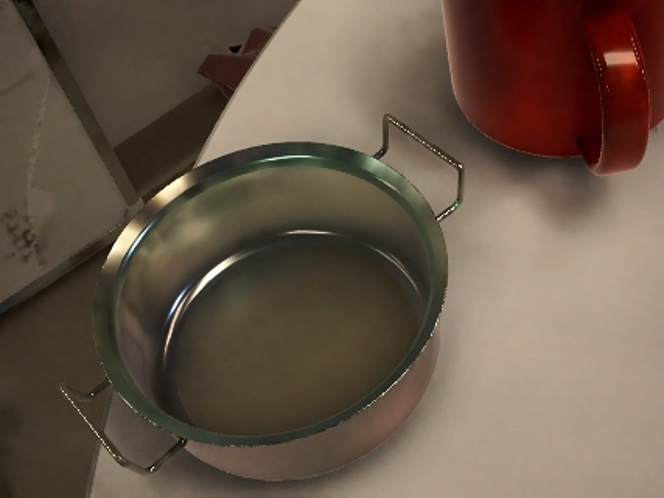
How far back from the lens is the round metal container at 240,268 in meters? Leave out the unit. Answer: 0.307
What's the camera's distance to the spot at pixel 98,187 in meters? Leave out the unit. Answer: 1.237
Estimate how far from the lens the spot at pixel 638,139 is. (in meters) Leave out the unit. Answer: 0.257
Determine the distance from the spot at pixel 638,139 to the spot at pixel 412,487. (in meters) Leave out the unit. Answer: 0.114
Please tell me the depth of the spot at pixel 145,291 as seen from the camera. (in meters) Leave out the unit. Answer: 0.284
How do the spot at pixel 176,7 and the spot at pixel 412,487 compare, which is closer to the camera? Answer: spot at pixel 412,487
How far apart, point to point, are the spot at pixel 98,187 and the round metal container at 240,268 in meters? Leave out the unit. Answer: 0.976
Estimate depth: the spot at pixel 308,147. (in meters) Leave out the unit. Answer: 0.283
